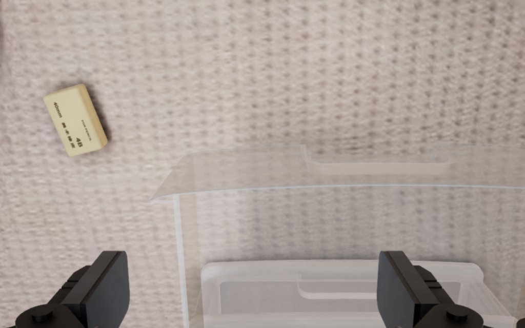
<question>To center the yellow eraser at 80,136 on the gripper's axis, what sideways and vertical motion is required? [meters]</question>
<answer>left by 0.116; up by 0.021</answer>
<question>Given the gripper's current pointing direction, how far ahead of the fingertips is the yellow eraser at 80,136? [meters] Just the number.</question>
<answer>0.149</answer>
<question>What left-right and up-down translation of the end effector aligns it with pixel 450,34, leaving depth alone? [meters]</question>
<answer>right by 0.122; up by 0.086</answer>
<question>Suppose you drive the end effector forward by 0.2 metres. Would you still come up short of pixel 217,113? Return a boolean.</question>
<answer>false</answer>
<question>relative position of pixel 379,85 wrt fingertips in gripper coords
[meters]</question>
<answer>right by 0.080; up by 0.054; forward by 0.159</answer>
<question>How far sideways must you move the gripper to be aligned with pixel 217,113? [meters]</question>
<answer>left by 0.027</answer>
